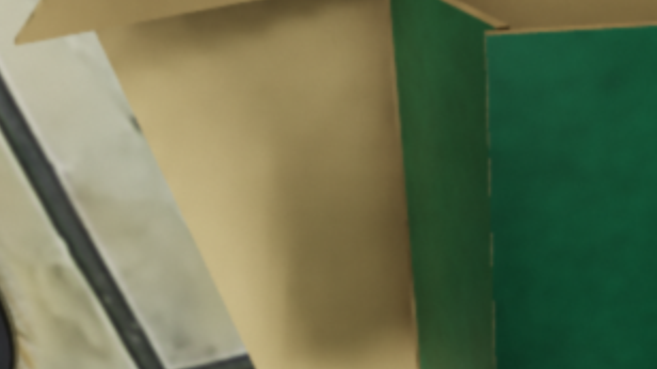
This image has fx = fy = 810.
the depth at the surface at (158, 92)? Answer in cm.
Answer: Around 14.0 cm.
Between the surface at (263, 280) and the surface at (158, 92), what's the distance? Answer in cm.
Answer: Around 3.8 cm.
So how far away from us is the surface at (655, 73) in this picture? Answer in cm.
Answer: Around 8.5 cm.
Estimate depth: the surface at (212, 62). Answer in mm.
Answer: Around 136 mm.
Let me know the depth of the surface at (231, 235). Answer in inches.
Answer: Around 5.9 in.
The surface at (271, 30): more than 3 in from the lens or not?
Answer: Yes.
